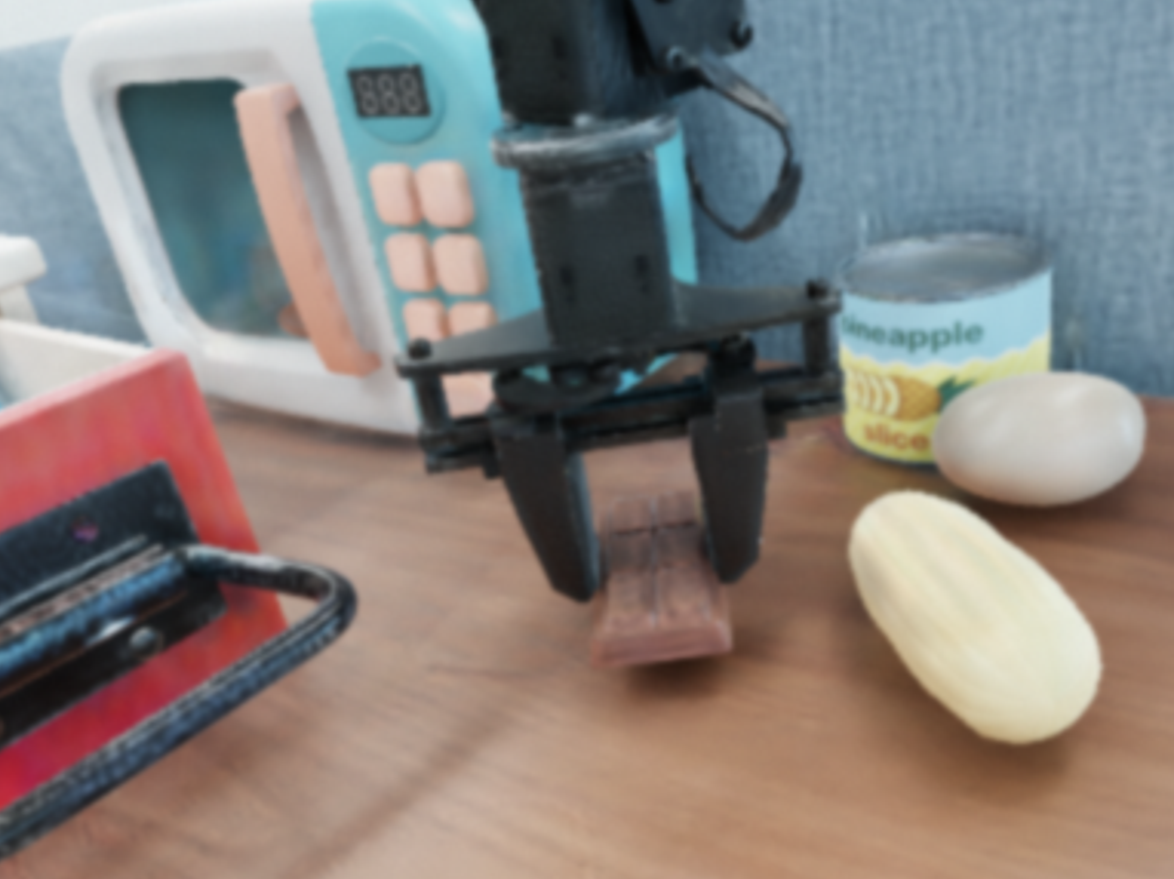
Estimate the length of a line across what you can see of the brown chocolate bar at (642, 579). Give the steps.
True span ≈ 2.8 cm
Opposite edges: (599, 585), (712, 570)
Span in the image = √((712 − 599)² + (585 − 570)²) = 114 px
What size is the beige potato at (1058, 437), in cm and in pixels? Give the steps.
True span ≈ 5.5 cm
Opposite edges: (931, 437), (1143, 437)
Span in the image = 1143 − 931 = 212 px
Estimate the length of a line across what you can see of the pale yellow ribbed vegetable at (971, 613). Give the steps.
True span ≈ 3.4 cm
Opposite edges: (912, 673), (1029, 556)
Span in the image = √((1029 − 912)² + (673 − 556)²) = 165 px
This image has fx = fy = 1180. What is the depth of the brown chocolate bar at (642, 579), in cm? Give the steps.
Distance from the camera = focal length × true span ÷ span in the image = 1180 × 2.8 ÷ 114 = 29.0 cm
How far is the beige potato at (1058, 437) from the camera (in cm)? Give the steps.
Distance from the camera = focal length × true span ÷ span in the image = 1180 × 5.5 ÷ 212 = 30.6 cm
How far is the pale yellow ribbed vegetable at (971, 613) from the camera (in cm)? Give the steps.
Distance from the camera = focal length × true span ÷ span in the image = 1180 × 3.4 ÷ 165 = 24.3 cm
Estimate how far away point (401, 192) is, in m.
0.369
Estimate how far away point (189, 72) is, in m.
0.409
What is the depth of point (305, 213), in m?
0.388
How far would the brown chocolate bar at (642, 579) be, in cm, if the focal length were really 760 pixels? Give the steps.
Distance from the camera = focal length × true span ÷ span in the image = 760 × 2.8 ÷ 114 = 18.7 cm
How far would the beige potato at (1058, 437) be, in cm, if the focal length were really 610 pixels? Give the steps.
Distance from the camera = focal length × true span ÷ span in the image = 610 × 5.5 ÷ 212 = 15.8 cm
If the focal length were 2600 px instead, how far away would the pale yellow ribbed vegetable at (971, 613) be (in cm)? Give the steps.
Distance from the camera = focal length × true span ÷ span in the image = 2600 × 3.4 ÷ 165 = 53.6 cm
